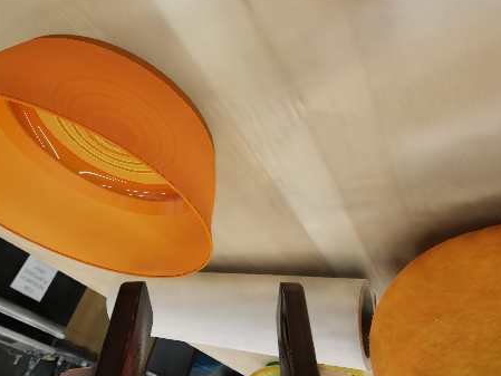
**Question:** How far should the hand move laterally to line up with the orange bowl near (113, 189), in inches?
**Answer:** left by 2.4 inches

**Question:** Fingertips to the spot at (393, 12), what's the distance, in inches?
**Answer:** 3.9 inches

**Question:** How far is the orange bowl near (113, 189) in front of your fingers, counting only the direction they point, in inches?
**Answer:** 3.5 inches

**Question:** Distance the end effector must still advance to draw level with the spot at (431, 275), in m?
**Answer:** 0.021 meters

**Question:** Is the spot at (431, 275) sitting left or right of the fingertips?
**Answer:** right

